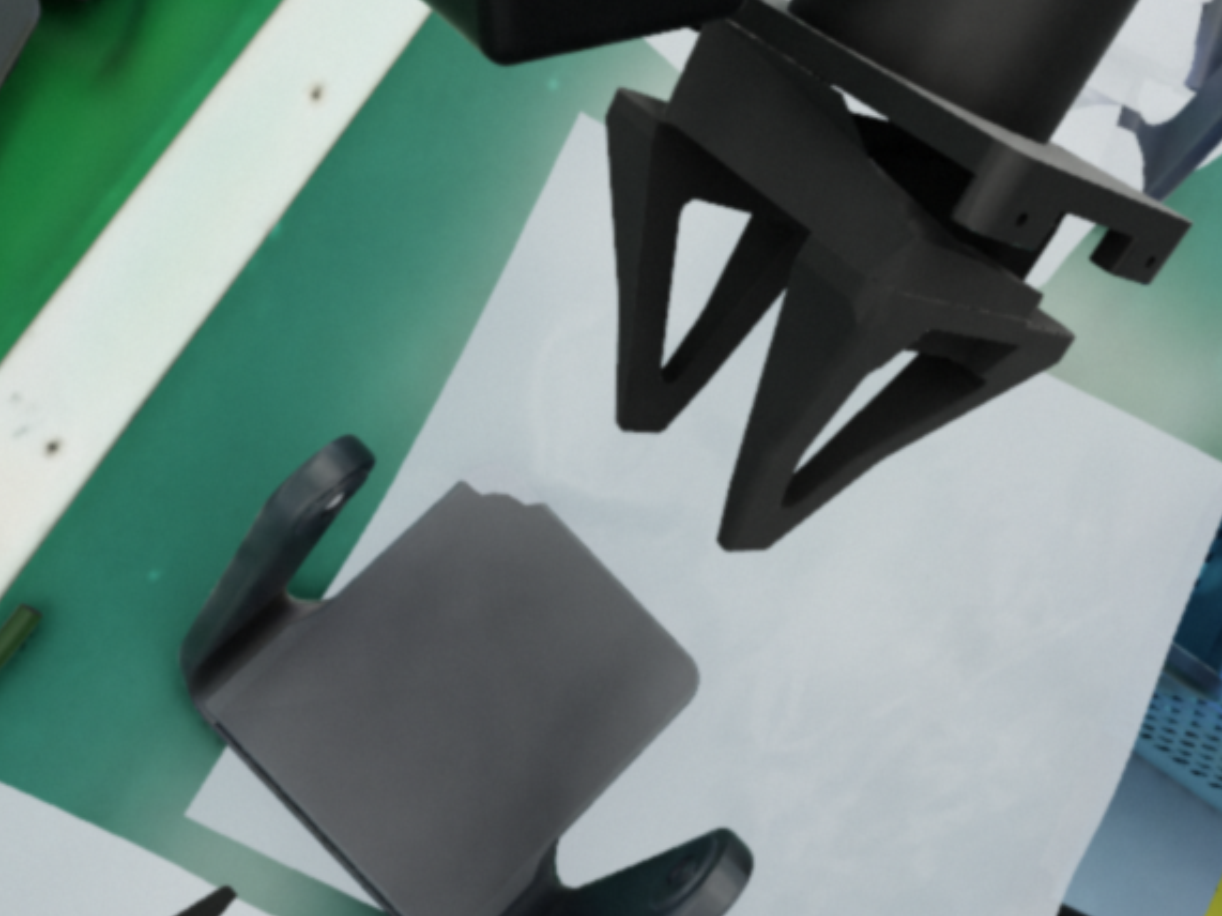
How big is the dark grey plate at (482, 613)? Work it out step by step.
True size ≈ 14.5 cm
Edges: (325, 835), (607, 567)
Apparent size = √((607 - 325)² + (835 - 567)²) = 389 px
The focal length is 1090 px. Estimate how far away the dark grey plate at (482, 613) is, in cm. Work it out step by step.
Distance = focal length × true size / apparent size = 1090 × 14.5 / 389 = 40.6 cm
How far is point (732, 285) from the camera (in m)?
0.263
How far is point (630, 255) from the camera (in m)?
0.238
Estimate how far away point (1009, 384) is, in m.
0.221
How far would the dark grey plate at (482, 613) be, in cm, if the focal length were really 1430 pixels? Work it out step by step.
Distance = focal length × true size / apparent size = 1430 × 14.5 / 389 = 53.3 cm
